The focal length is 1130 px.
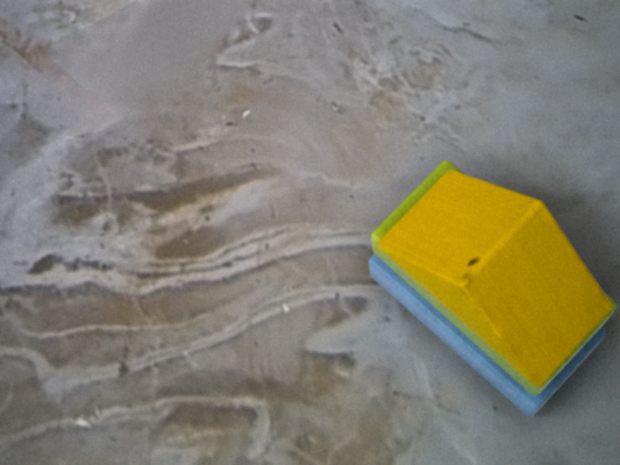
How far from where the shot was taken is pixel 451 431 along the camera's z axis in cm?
30.6

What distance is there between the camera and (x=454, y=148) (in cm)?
33.1

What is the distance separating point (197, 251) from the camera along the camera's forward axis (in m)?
0.328

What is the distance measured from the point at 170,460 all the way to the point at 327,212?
83mm

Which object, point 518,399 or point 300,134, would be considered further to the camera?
point 300,134

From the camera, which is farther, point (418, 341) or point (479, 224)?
point (418, 341)

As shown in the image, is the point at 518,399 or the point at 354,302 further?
the point at 354,302

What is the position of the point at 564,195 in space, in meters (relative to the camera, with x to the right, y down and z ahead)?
(0.073, -0.010, 0.324)

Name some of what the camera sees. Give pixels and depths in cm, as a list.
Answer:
- yellow block [514, 279]: 26.3 cm

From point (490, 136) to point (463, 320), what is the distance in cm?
7.3

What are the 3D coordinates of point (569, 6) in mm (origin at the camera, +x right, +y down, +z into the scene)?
(78, -68, 342)

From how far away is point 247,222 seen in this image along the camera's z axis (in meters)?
0.329

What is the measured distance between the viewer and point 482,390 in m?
0.309

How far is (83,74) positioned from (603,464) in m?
0.191

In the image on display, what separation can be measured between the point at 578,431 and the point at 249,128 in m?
0.129

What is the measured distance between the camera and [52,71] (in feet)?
1.146

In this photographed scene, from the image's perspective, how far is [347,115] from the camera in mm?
337

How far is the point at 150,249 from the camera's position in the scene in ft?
1.079
